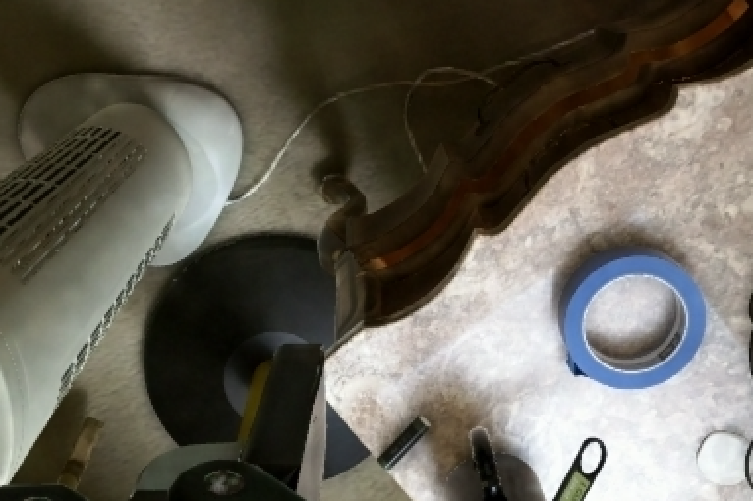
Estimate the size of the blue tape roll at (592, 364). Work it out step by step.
Real size ≈ 11.0 cm
Edge pixels: (558, 317), (705, 317)
Apparent size = 705 - 558 = 147 px
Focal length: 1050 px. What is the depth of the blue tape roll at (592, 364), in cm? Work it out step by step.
Depth = focal length × real size / apparent size = 1050 × 11.0 / 147 = 78.6 cm
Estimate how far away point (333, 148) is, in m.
1.338
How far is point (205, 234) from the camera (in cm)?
134.1
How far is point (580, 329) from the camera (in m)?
0.788
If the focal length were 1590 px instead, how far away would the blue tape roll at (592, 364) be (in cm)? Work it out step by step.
Depth = focal length × real size / apparent size = 1590 × 11.0 / 147 = 119.0 cm
